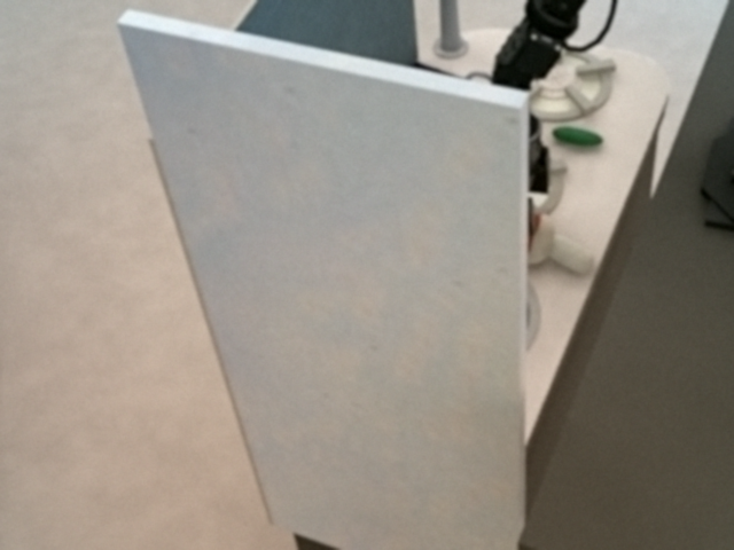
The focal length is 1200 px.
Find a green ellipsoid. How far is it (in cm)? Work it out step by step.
Location: (559, 133)
Endpoints: (551, 132), (603, 140)
Size in pixels = sqrt((603 - 551)^2 + (140 - 132)^2) = 53 px
True size ≈ 5.6 cm
Distance = focal length * true size / size in pixels = 1200 * 5.6 / 53 = 126.8 cm
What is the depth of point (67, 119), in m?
2.354
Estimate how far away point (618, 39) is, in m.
2.354
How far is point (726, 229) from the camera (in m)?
1.058
